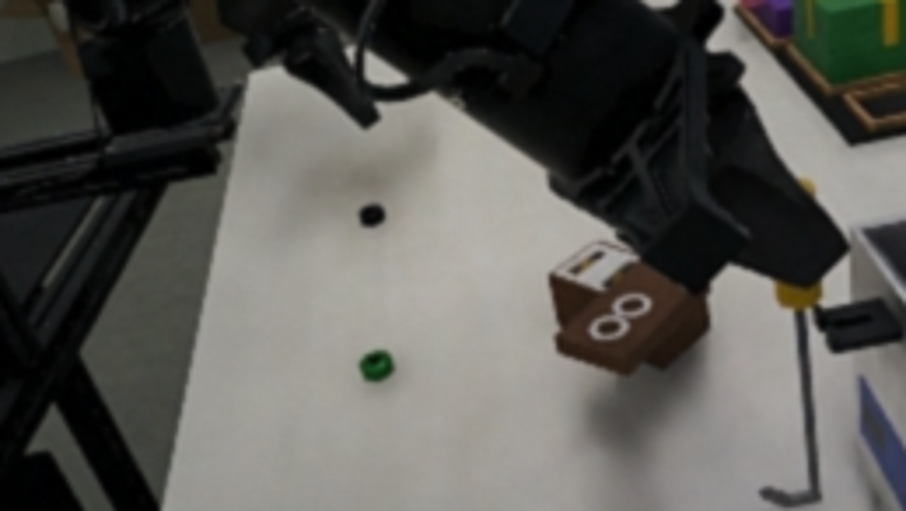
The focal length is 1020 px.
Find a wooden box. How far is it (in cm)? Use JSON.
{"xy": [641, 302], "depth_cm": 49.9}
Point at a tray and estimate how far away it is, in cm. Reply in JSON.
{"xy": [893, 106], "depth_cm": 71.9}
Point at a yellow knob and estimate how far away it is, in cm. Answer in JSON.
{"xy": [813, 299], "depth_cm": 34.8}
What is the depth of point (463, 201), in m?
0.734
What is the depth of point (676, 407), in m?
0.502
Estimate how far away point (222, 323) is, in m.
0.653
